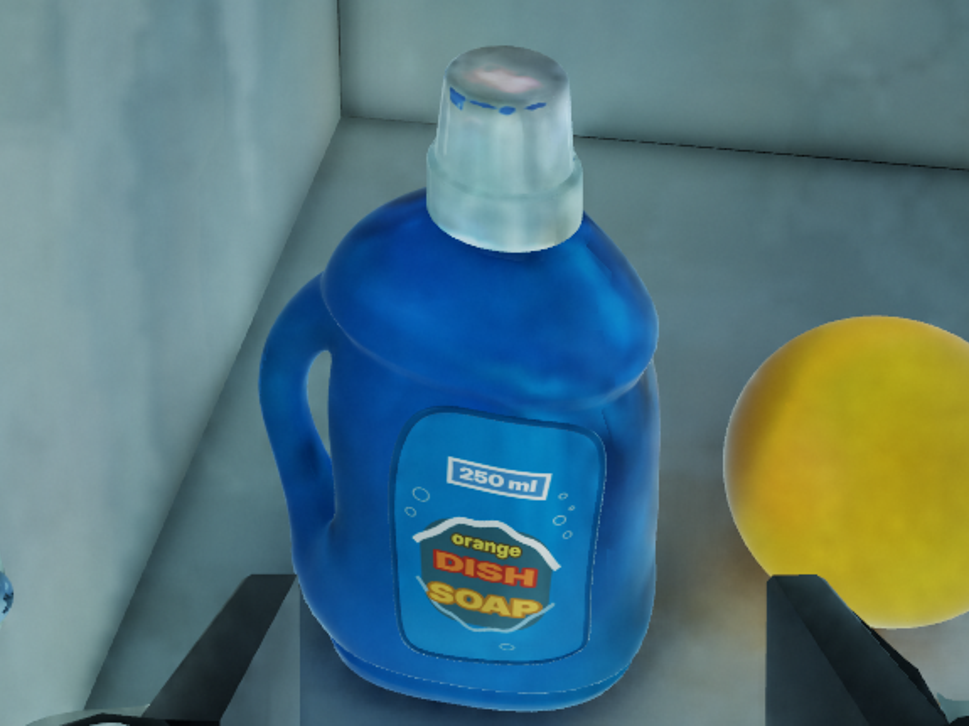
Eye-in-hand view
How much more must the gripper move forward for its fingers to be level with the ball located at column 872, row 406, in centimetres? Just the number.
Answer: 9.8
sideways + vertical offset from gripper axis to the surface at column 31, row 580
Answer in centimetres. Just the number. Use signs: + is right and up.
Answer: [-8.0, -1.8]
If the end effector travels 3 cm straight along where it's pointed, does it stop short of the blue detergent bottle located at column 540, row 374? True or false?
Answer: true
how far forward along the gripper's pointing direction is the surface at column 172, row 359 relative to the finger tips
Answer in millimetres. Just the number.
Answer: 143
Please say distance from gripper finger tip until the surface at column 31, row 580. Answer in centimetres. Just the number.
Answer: 11.2
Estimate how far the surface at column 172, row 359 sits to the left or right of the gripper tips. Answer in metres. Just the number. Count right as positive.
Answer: -0.071
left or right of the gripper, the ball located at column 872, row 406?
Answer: right
